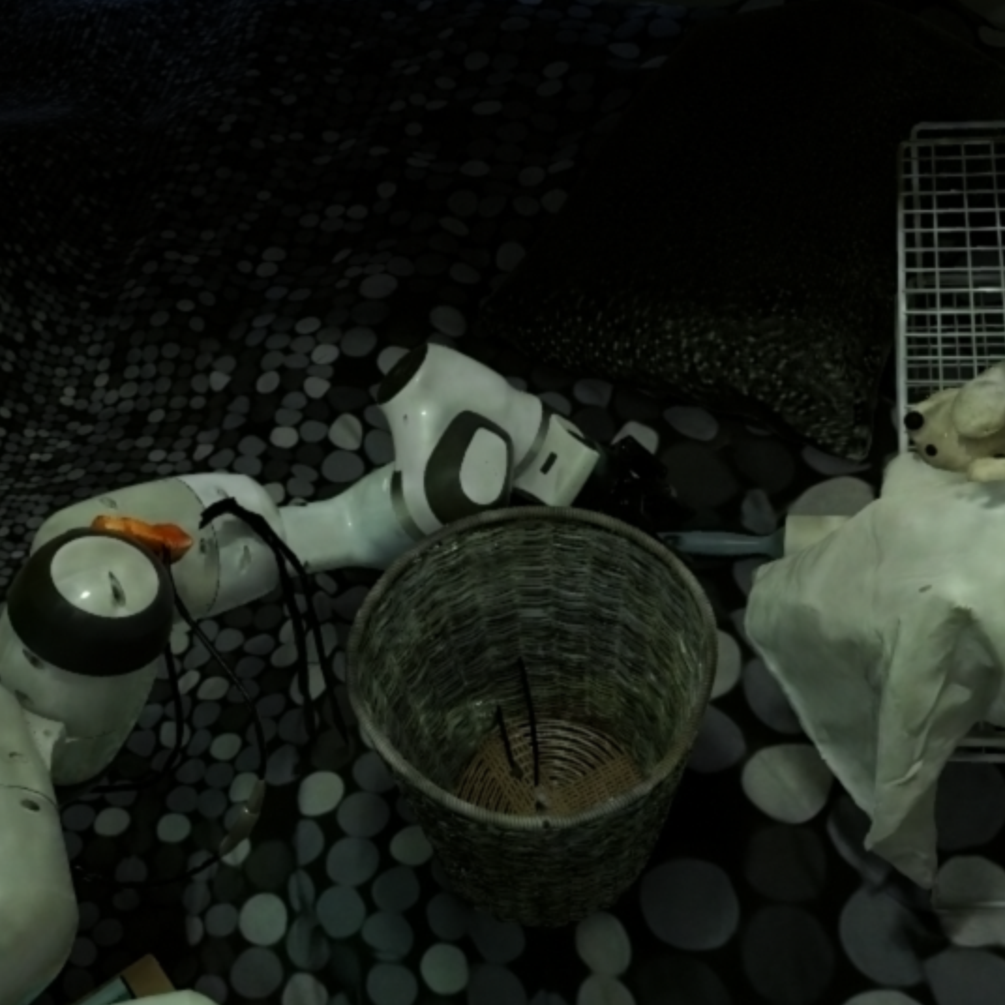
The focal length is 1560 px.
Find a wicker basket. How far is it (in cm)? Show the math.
Position in the image: (563, 855)
Endpoints: (398, 789), (712, 610)
Apparent span = sqrt((712 - 398)**2 + (789 - 610)**2) = 361 px
Real span ~ 26.8 cm
Depth = focal length * real span / apparent span = 1560 * 26.8 / 361 = 115.8 cm
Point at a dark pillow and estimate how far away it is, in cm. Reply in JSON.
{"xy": [779, 270], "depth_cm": 168.1}
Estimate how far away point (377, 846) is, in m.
1.368
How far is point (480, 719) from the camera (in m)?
1.395
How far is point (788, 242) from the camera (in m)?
1.700
